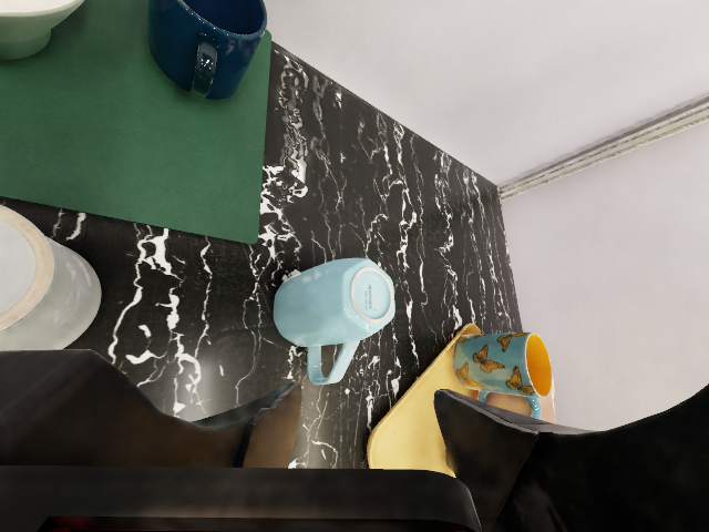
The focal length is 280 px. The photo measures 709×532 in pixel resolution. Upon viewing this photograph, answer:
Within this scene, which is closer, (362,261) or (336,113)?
(362,261)

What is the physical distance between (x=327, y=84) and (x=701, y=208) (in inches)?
28.36

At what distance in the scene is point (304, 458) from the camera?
27.9 centimetres

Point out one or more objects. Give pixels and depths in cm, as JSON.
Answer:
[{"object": "light blue mug", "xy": [343, 289], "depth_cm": 21.8}]

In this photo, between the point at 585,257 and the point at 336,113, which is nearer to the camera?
the point at 336,113

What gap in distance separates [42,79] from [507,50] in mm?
559

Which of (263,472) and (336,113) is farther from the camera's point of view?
(336,113)

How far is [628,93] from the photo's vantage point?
52.1cm

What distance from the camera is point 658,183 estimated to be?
57.4cm

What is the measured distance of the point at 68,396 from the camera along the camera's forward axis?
0.093 feet

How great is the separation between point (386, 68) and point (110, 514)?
55.4cm

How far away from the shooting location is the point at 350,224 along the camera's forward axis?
38.7 cm

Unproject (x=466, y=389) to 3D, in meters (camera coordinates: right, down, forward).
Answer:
(0.186, 0.204, 0.462)

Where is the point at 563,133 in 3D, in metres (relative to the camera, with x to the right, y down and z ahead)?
(0.465, -0.295, 0.621)

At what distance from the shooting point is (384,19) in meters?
0.383

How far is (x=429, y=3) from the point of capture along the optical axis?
36.7 cm

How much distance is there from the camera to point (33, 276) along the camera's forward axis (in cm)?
12.8
